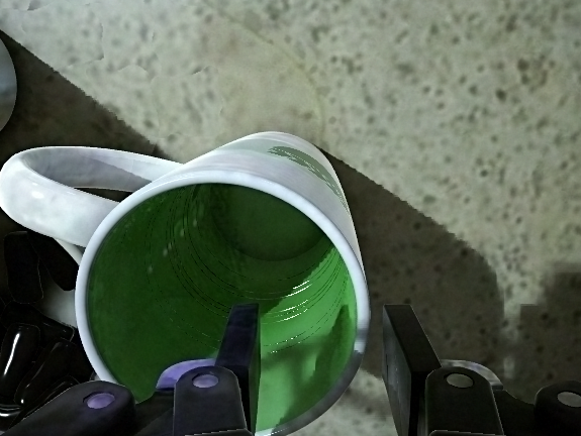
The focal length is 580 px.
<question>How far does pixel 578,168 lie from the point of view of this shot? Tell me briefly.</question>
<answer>The distance between the lens and pixel 578,168 is 11.6 inches.</answer>
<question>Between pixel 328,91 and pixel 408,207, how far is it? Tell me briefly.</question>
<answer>The 3D distance between pixel 408,207 and pixel 328,91 comes to 2.9 inches.</answer>
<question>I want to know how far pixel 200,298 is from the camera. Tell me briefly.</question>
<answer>From the lens, pixel 200,298 is about 9.7 inches away.</answer>
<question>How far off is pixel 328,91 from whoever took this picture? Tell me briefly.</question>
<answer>Along the camera's viewing axis, pixel 328,91 is 11.5 inches out.</answer>
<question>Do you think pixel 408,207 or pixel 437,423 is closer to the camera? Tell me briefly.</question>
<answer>Out of pixel 408,207 and pixel 437,423, closest to the camera is pixel 437,423.</answer>
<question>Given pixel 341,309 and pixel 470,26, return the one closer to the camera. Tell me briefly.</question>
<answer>Depth-wise, of pixel 341,309 and pixel 470,26, the nearer is pixel 341,309.</answer>
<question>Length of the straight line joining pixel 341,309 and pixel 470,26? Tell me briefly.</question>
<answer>A string stretched from pixel 341,309 to pixel 470,26 would measure 6.4 inches.</answer>
